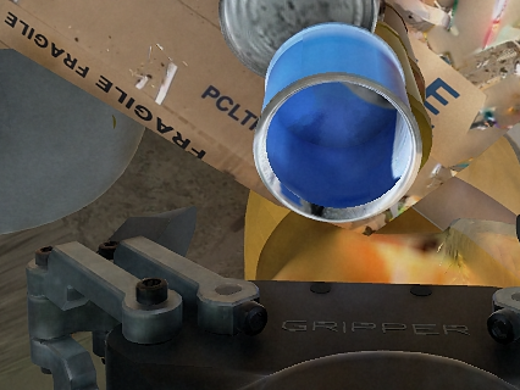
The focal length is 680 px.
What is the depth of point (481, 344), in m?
0.115
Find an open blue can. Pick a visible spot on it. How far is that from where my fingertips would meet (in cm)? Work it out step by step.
Where the fingertips would meet: at (353, 206), depth ≈ 23.2 cm
Open blue can: at (324, 163), depth ≈ 33.0 cm
Forward = object depth − fingertip depth = 33.0 − 23.2 = 9.8 cm
Right of the fingertips ≈ -0.8 cm
Down from the fingertips ≈ -0.5 cm
Distance = √(forward² + right² + down²) = √(9.8² + (-0.8)² + (-0.5)²) = 9.8 cm
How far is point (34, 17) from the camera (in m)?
0.539
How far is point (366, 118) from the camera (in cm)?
33.9
